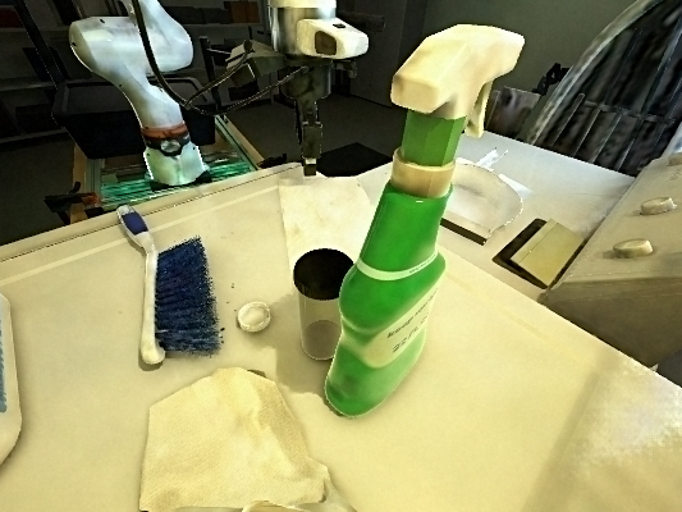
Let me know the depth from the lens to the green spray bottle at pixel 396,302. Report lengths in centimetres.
The z-distance from the camera to the green spray bottle at pixel 396,302 is 17.2 cm.
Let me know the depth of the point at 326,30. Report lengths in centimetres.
The z-distance from the camera to the point at 326,30 is 35.2 cm.
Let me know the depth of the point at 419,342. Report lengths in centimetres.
The z-distance from the camera to the point at 419,342 is 26.4 cm.
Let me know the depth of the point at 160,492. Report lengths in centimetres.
The z-distance from the camera to the point at 160,492 is 19.9 cm.
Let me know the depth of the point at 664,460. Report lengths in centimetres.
The z-distance from the camera to the point at 664,460 is 23.9 cm.
